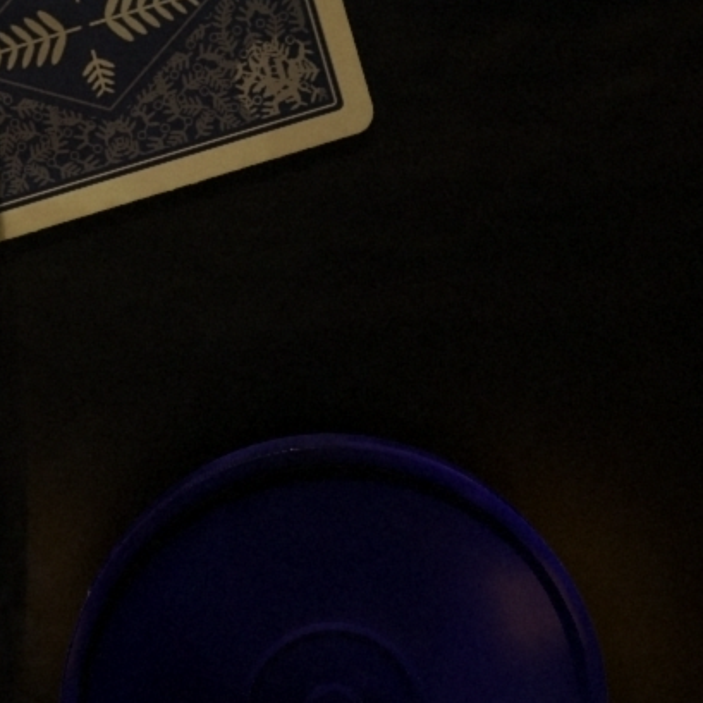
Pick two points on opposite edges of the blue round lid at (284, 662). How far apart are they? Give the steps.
Physical span ≈ 8.6 cm
Edges: (65, 662), (602, 662)
Span in pixels = 602 - 65 = 537 px
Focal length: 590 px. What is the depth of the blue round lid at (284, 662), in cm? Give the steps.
Depth = focal length * physical span / span in pixels = 590 * 8.6 / 537 = 9.4 cm
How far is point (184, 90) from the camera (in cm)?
10.3
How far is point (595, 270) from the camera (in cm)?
10.5
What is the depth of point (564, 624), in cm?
9.5
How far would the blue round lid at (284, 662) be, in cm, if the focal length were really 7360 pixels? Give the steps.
Depth = focal length * physical span / span in pixels = 7360 * 8.6 / 537 = 117.9 cm
